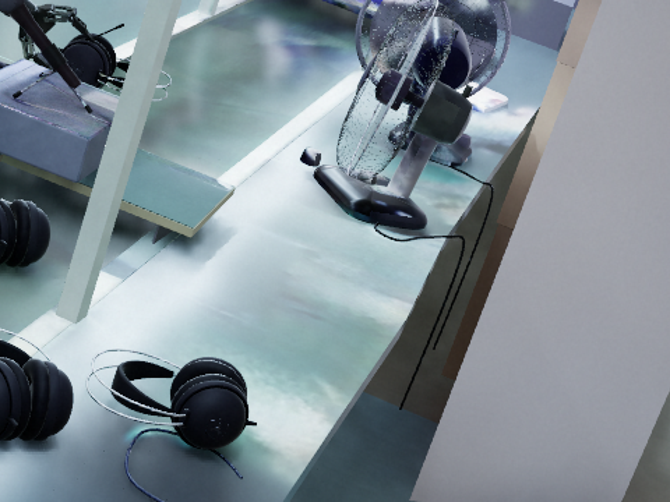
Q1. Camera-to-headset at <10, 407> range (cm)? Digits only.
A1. 226

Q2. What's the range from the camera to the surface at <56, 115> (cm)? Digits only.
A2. 304

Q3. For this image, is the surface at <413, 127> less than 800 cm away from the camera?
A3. Yes.

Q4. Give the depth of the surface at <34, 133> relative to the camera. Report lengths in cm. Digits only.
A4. 301

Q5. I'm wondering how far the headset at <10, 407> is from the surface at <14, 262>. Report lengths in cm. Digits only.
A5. 59

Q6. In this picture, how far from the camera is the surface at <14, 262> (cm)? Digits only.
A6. 281

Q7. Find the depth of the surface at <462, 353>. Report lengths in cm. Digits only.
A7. 486

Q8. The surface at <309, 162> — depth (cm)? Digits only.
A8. 367

